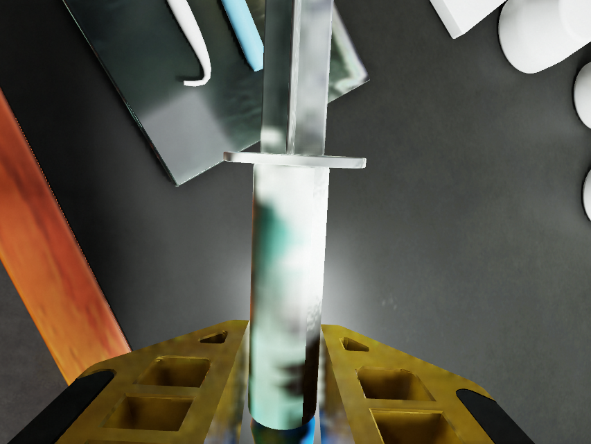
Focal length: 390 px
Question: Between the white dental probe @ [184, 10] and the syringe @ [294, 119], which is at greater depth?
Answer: white dental probe

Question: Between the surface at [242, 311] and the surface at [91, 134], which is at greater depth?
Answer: surface at [242, 311]

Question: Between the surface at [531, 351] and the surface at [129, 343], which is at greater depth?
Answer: surface at [531, 351]

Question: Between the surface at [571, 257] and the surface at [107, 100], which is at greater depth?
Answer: surface at [571, 257]

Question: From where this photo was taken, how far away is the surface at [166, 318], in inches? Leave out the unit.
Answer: 5.7

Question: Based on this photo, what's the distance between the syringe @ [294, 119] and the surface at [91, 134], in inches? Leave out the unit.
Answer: 3.5

